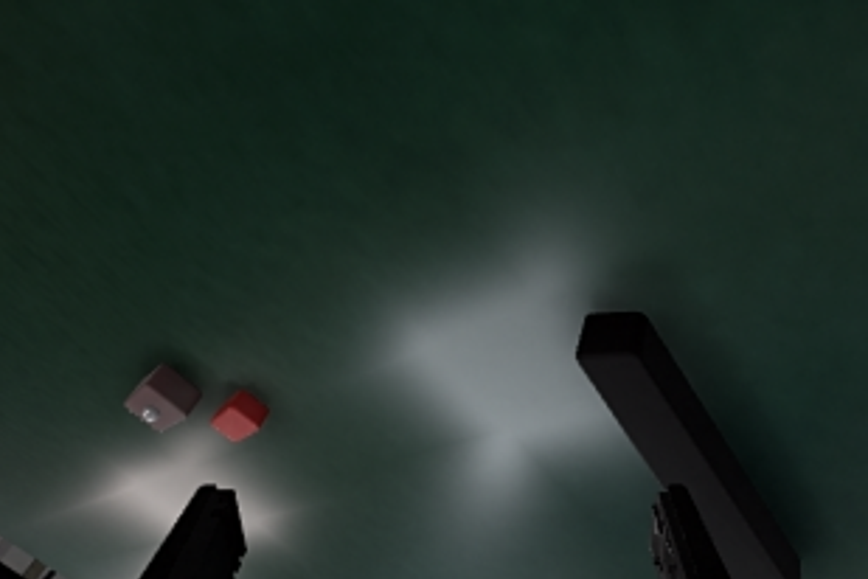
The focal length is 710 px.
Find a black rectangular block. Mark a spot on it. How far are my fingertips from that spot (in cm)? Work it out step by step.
Where the fingertips would meet: pixel (443, 520), depth ≈ 14.3 cm
Black rectangular block: pixel (636, 366), depth ≈ 19.0 cm
Forward = object depth − fingertip depth = 19.0 − 14.3 = 4.7 cm
Right of the fingertips ≈ 4.8 cm
Down from the fingertips ≈ -2.9 cm
Straight-line distance = √(forward² + right² + down²) = √(4.7² + 4.8² + (-2.9)²) = 7.3 cm
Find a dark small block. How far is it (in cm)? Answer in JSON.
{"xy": [161, 411], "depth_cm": 28.3}
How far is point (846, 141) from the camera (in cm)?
15.3
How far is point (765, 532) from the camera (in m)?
0.234
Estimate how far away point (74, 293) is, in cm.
26.7
